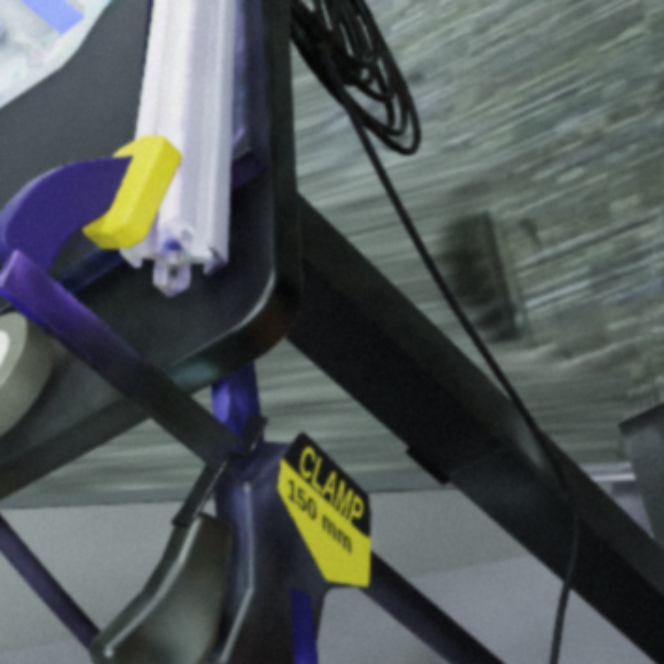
From where the camera is, is the spot at pixel (174, 635) the more distant one compared to the spot at pixel (623, 477)? Reply YES or NO.
NO
Find the real distance, not the image one, between the spot at pixel (270, 588) and the spot at pixel (174, 635). Round it.
approximately 4 centimeters
How far away does the spot at pixel (593, 53) sit from the point where this was shot? Round it.
approximately 186 centimeters
